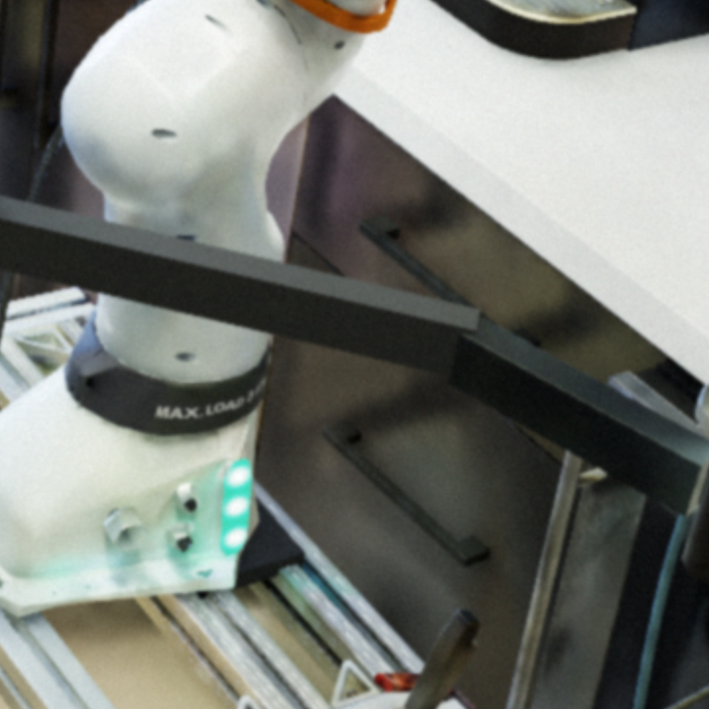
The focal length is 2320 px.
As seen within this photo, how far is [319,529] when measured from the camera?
7.268ft

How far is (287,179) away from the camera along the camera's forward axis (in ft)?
6.939

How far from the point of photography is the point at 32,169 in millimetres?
2503

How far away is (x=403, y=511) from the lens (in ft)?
6.709

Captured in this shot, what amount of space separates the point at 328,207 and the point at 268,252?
2.201 ft

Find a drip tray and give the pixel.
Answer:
(545, 0)

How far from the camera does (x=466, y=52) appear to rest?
2.033 metres

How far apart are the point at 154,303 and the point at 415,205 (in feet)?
3.406

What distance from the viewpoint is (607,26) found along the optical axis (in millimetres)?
2046

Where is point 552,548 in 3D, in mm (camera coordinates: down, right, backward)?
(149, 152, -1788)

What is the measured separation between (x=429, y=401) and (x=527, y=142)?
0.831 feet

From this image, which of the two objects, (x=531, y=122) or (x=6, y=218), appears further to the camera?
(x=531, y=122)

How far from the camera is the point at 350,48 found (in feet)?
4.506

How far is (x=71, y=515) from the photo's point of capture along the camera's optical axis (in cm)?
144.1

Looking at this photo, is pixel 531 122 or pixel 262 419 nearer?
pixel 531 122

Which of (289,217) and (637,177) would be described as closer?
(637,177)

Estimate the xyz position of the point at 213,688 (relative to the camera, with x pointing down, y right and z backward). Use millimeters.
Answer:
(212, -90, -1477)

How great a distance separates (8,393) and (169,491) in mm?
229
